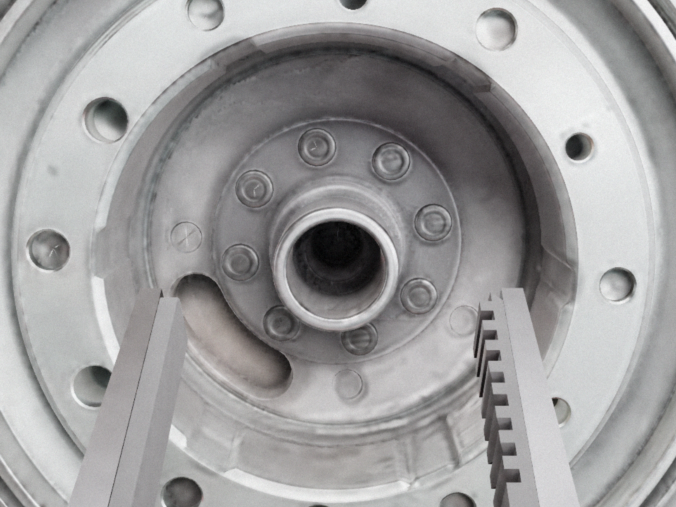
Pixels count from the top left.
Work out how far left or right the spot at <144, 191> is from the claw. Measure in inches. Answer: Left 2.0 in.
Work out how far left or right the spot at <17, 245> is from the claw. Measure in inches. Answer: Left 2.7 in.
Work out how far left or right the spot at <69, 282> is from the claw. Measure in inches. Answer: Left 2.3 in.
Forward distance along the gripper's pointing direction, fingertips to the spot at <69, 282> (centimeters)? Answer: ~3.1 cm.
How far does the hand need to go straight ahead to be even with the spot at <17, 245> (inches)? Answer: ~1.4 in.
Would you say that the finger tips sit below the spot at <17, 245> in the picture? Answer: Yes.
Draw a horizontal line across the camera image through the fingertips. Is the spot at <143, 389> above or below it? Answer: Below.
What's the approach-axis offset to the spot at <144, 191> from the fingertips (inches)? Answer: ~2.7 in.
